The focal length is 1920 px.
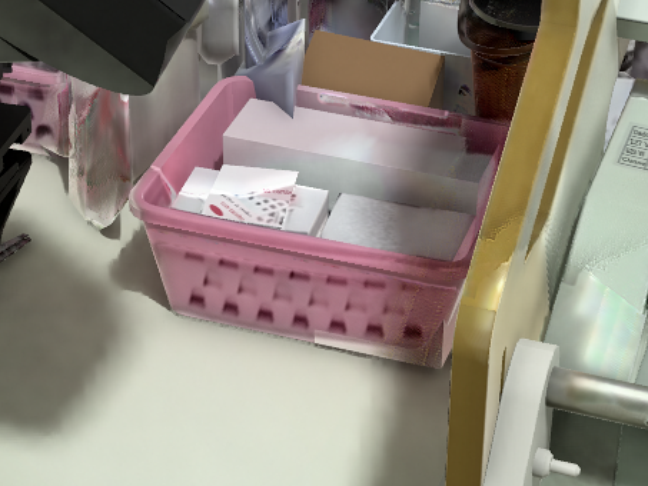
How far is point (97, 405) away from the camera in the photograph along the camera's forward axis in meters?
1.009

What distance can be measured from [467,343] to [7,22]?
8.27 inches

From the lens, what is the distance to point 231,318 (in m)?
1.061

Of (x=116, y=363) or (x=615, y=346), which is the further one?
(x=116, y=363)

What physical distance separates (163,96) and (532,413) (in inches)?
18.68

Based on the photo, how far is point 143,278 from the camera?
43.54 inches

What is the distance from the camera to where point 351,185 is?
1.079 metres

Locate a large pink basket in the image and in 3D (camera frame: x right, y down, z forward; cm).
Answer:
(331, 290), at (0.4, 2.5, 101.9)

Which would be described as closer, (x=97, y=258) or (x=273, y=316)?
(x=273, y=316)

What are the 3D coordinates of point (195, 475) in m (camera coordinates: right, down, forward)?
(-0.064, 0.116, 0.964)

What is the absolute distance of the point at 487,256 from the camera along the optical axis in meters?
0.695

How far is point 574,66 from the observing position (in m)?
0.743

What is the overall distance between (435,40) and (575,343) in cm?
48.7

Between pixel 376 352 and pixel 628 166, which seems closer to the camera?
pixel 628 166

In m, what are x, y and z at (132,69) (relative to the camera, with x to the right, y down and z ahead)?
(-0.069, -0.063, 0.697)

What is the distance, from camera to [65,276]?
1.106 metres

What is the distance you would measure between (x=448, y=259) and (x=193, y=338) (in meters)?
0.153

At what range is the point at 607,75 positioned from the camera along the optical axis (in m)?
0.829

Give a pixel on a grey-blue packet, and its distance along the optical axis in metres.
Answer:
(278,70), 1.112 metres
